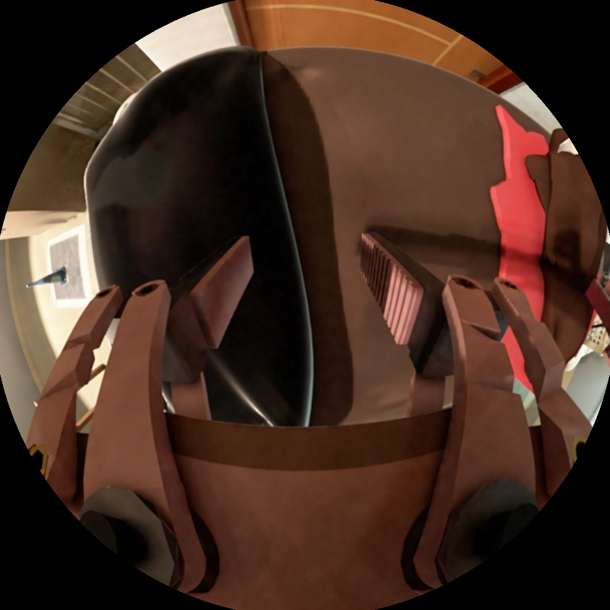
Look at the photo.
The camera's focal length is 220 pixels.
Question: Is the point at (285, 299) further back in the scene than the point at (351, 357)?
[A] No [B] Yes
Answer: [A] No

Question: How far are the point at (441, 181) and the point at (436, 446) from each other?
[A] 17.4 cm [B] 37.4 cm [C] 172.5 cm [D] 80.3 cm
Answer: [A] 17.4 cm

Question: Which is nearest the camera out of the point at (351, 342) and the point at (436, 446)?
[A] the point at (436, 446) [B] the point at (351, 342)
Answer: [A] the point at (436, 446)

